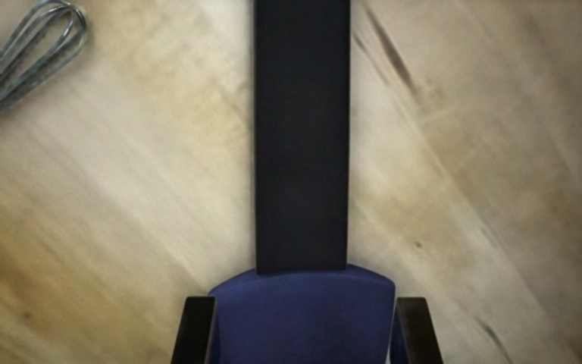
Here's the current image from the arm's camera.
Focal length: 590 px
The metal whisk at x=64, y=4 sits 11.1 cm from the gripper's fingertips.
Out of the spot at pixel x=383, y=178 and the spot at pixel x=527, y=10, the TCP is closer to the spot at pixel x=383, y=178.
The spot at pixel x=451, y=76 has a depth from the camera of 18.8 cm.
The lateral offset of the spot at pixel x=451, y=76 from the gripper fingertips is 4.8 cm to the right.
